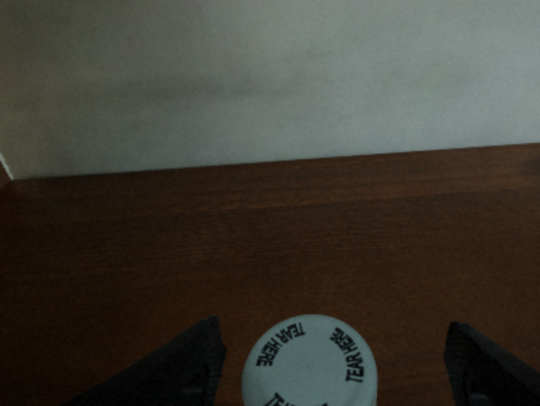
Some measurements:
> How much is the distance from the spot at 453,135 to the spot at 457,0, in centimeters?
approximately 20.7 cm
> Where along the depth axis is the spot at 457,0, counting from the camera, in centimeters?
approximately 43.0 cm
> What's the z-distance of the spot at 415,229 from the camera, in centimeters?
approximately 37.5 cm
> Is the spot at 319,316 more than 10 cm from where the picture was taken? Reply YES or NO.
NO
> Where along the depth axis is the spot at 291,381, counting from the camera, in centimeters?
approximately 7.4 cm
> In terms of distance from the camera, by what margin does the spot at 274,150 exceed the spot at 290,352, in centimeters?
approximately 49.1 cm
